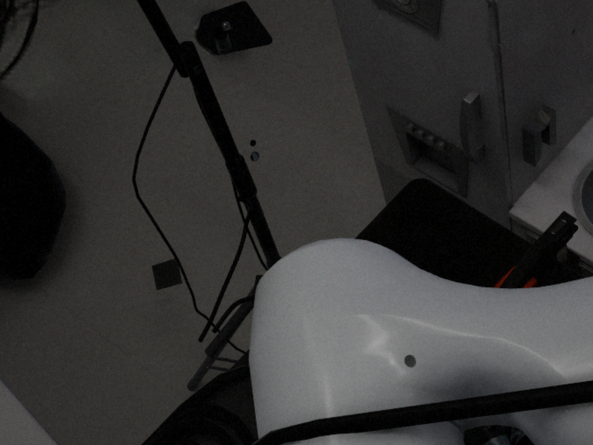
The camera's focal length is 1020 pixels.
### Please report the distance between the lens and the spot at pixel <236, 38>.
1. 4.73 m
2. 2.28 m
2.

### The spot at pixel <455, 29> and the spot at pixel <275, 257>: how much farther off is the second one?
1. 0.07 m
2. 0.19 m
3. 0.12 m
4. 0.04 m
2.

### Looking at this photo, what's the depth of the spot at pixel <509, 296>?
1. 0.32 m
2. 0.52 m
2.

### Say whether the spot at pixel <582, 15> sits closer to the lens than the spot at pixel <393, 361> does.
1. Yes
2. No
2.

### Quick one: depth of the spot at pixel <214, 346>?
1. 1.49 m
2. 5.93 m
3. 2.98 m
1.

